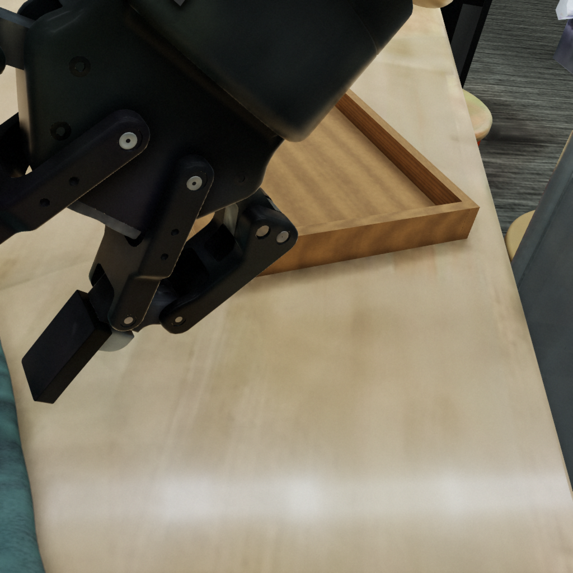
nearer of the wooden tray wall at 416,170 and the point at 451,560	point at 451,560
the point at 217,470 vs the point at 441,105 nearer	point at 217,470
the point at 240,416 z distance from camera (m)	0.27
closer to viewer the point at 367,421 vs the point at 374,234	point at 367,421
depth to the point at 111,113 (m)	0.15
